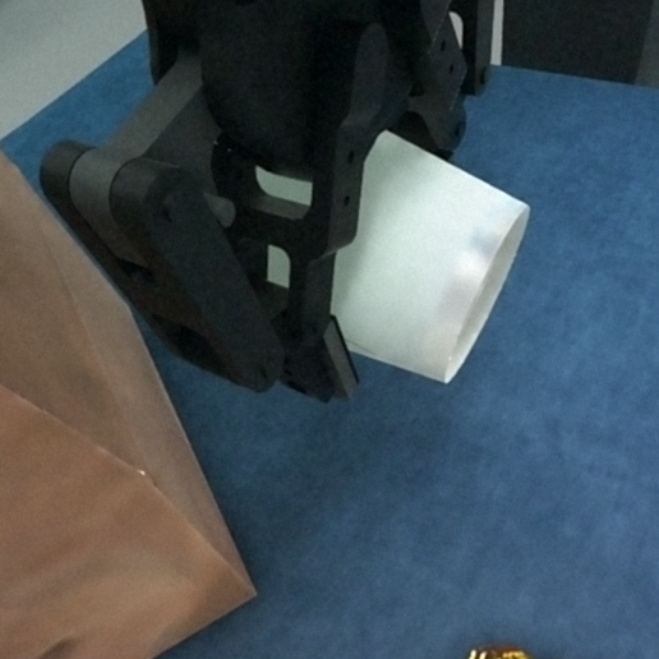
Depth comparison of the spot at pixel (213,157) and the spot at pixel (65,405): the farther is the spot at pixel (65,405).
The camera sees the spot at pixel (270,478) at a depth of 29.7 cm.
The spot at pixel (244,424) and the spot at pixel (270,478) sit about 3.6 cm from each other.
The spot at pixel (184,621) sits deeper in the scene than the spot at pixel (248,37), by 14.5 cm.
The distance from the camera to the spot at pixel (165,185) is 9.2 cm.
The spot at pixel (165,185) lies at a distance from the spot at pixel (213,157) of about 4.8 cm.
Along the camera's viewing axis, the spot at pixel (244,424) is 32.0 cm out.
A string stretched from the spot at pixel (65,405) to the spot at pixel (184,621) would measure 13.0 cm.
